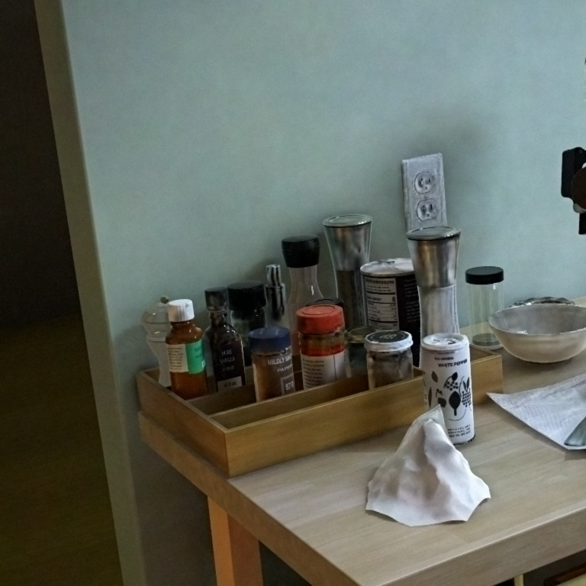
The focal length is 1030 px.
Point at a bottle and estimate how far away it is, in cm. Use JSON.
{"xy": [190, 356], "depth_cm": 117.2}
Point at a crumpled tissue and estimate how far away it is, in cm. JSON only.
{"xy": [416, 475], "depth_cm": 95.7}
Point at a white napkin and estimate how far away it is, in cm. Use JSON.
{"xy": [558, 405], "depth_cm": 116.6}
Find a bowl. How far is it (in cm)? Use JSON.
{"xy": [558, 339], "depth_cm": 126.3}
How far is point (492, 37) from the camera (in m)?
1.449
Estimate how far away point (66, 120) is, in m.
1.232
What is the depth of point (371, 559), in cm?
87.0
